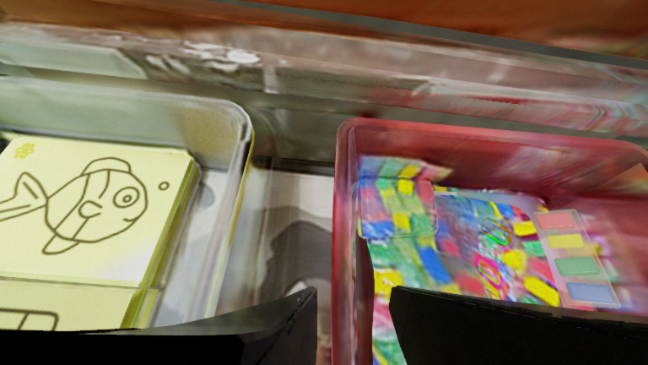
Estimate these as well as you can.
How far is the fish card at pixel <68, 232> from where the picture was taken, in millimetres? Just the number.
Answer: 122
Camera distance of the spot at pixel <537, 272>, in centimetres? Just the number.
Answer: 14.7
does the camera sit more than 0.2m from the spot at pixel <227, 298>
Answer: No.
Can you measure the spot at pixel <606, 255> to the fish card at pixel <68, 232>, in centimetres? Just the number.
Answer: 33.5
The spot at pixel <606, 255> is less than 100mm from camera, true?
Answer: No.
